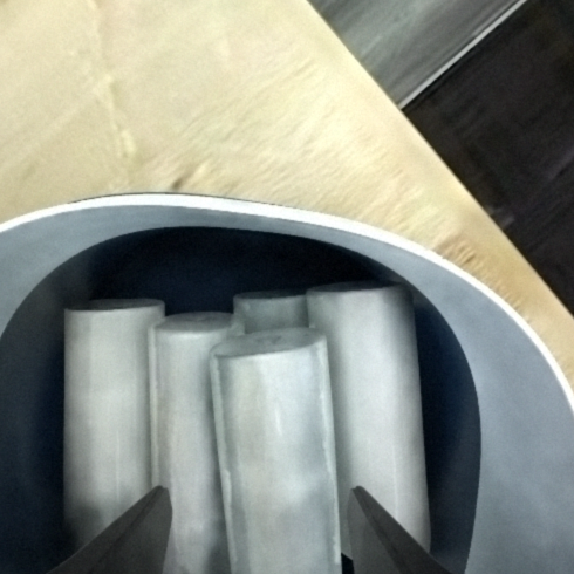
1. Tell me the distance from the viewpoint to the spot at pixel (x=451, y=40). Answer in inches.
Depth: 39.6 in.
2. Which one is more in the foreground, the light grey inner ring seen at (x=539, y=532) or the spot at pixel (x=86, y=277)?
The light grey inner ring seen at (x=539, y=532) is closer to the camera.
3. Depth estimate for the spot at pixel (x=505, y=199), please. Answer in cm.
The camera is 104.7 cm from the spot at pixel (x=505, y=199).
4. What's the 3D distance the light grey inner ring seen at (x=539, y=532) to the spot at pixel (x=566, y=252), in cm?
113.6 cm
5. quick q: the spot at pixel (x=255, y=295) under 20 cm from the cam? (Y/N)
Y
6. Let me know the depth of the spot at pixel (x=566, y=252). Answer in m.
Somewhere near 1.064 m.
